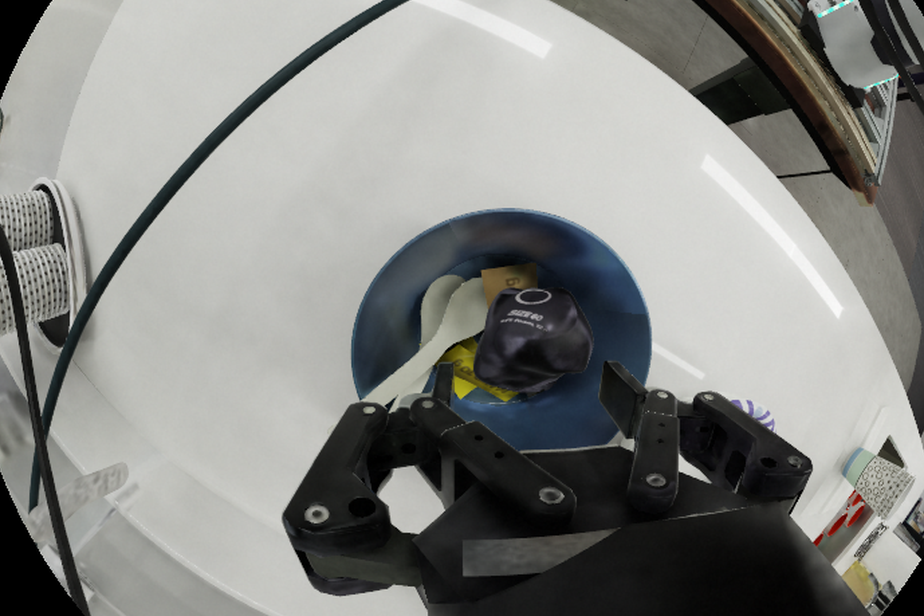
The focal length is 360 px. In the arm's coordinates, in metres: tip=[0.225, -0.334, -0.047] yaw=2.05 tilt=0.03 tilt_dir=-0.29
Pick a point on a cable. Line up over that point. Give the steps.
Cable: at (381, 10)
Going straight down, the gripper lands at: (518, 355)
Offset right in the picture ≈ -0.082 m
Offset up in the picture ≈ 0.196 m
Picture right, in the arm's axes = (cos(yaw), sin(yaw)) = (cos(2.05), sin(2.05)) = (-0.461, 0.887)
Picture up, in the arm's axes = (-sin(yaw), cos(yaw)) = (-0.887, -0.461)
Move = offset right × picture right + offset up × picture up = -0.082 × (-0.461, 0.887) + 0.196 × (-0.887, -0.461) = (-0.136, -0.163) m
New position = tip + move = (0.225, -0.334) + (-0.136, -0.163) = (0.089, -0.497) m
Distance to move = √((-0.136)² + (-0.163)²) = 0.212 m
Lined up to begin with (within 0.02 m)? 0.212 ≥ 0.02, so no
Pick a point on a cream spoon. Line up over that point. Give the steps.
Cream spoon: at (460, 310)
Going straight down, the gripper lands at: (518, 355)
Offset right in the picture ≈ -0.034 m
Offset up in the picture ≈ 0.013 m
Picture right, in the arm's axes = (cos(yaw), sin(yaw)) = (cos(2.05), sin(2.05)) = (-0.461, 0.887)
Picture up, in the arm's axes = (-sin(yaw), cos(yaw)) = (-0.887, -0.461)
Move = offset right × picture right + offset up × picture up = -0.034 × (-0.461, 0.887) + 0.013 × (-0.887, -0.461) = (0.004, -0.036) m
New position = tip + move = (0.225, -0.334) + (0.004, -0.036) = (0.229, -0.370) m
Distance to move = √(0.004² + (-0.036)²) = 0.036 m
Lined up to begin with (within 0.02 m)? 0.036 ≥ 0.02, so no
